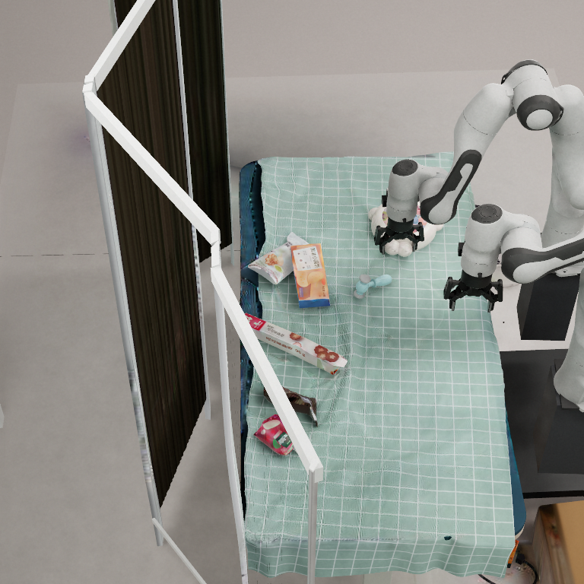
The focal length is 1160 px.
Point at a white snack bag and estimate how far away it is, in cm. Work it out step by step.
Pixel: (265, 265)
Endpoints: (273, 249), (291, 272)
Apparent size = sqrt((291 - 273)^2 + (272 - 249)^2) = 29 px
Physical size ≈ 9.2 cm
Depth = focal length * physical size / apparent size = 1160 * 9.2 / 29 = 368.0 cm
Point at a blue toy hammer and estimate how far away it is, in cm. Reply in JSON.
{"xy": [358, 293], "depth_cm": 337.7}
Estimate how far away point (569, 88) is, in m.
3.053
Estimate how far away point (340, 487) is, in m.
2.955
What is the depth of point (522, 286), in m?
3.698
